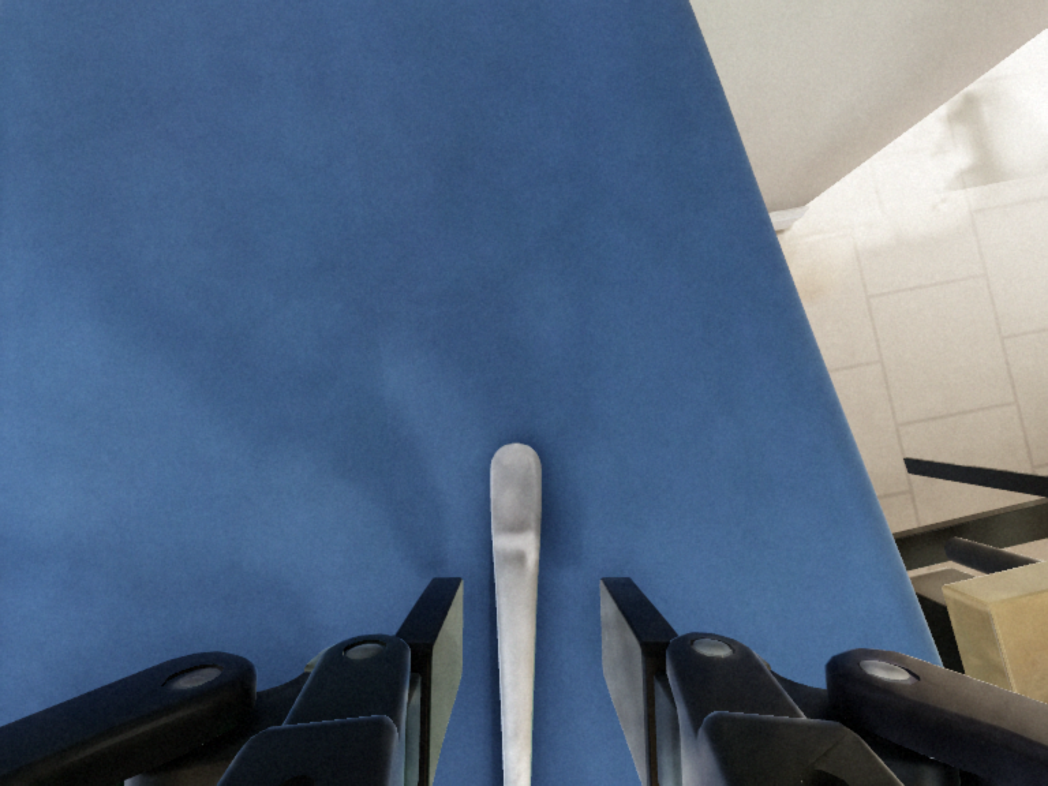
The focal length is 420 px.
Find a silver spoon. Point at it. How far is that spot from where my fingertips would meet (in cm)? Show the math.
Where the fingertips would meet: at (532, 622), depth ≈ 9.9 cm
Silver spoon: at (515, 662), depth ≈ 10.9 cm
Forward = object depth - fingertip depth = 10.9 - 9.9 = 1.0 cm
Right of the fingertips ≈ -0.4 cm
Down from the fingertips ≈ 1.6 cm
Distance = sqrt(forward^2 + right^2 + down^2) = sqrt(1.0^2 + (-0.4)^2 + 1.6^2) = 1.9 cm
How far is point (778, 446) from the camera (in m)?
0.12
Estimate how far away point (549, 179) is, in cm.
12.3
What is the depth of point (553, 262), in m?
0.12
